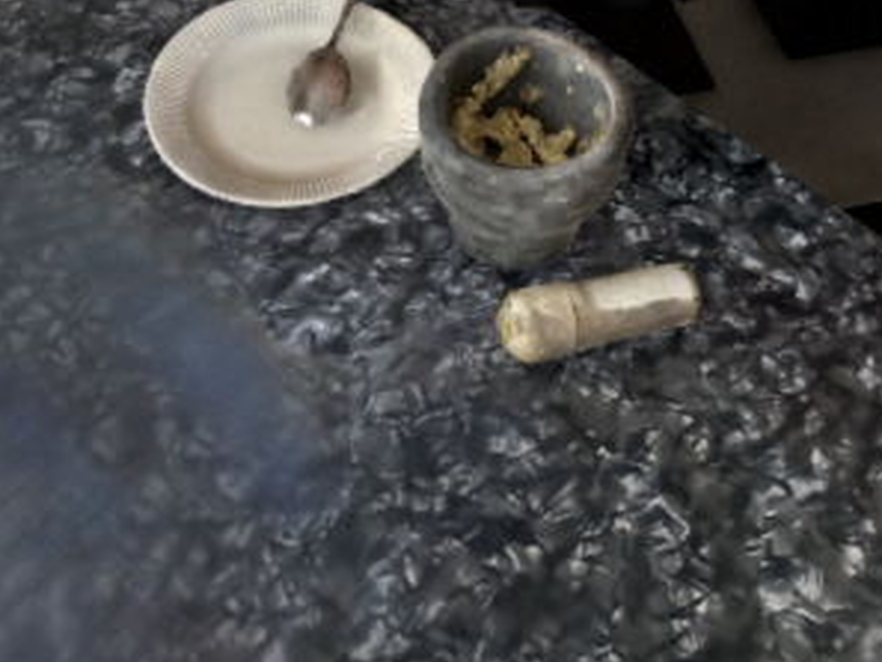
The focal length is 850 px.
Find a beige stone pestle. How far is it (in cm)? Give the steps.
Location: (559, 304)
Edge pixels: (499, 332), (697, 286)
Span in pixels = sqrt((697 - 499)**2 + (332 - 286)**2) = 203 px
Actual span ~ 10.7 cm
Distance = focal length * actual span / span in pixels = 850 * 10.7 / 203 = 44.8 cm
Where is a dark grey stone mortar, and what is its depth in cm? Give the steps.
Location: (530, 66)
Edge pixels: (527, 27), (527, 266)
Span in pixels = 266 - 27 = 239 px
Actual span ~ 12.4 cm
Distance = focal length * actual span / span in pixels = 850 * 12.4 / 239 = 44.1 cm
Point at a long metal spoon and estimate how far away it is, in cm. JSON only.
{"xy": [310, 78], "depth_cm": 52.6}
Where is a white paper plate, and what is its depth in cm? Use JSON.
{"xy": [206, 96], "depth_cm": 53.9}
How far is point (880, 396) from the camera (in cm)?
45.2
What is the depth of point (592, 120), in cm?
44.6
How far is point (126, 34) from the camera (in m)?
0.57
